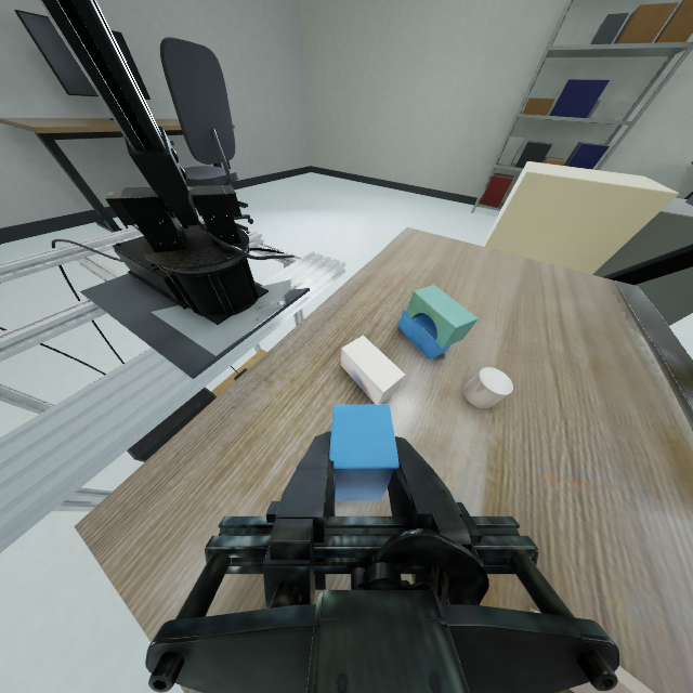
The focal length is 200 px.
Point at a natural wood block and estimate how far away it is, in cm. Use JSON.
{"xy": [374, 383], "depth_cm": 17.5}
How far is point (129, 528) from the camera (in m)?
0.13
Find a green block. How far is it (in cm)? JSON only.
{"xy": [434, 301], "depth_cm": 20.3}
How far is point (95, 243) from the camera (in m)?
0.38
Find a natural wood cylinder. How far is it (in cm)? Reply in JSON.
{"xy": [478, 392], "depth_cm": 18.6}
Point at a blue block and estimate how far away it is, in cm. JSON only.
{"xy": [373, 465], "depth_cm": 8.2}
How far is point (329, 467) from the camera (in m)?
0.08
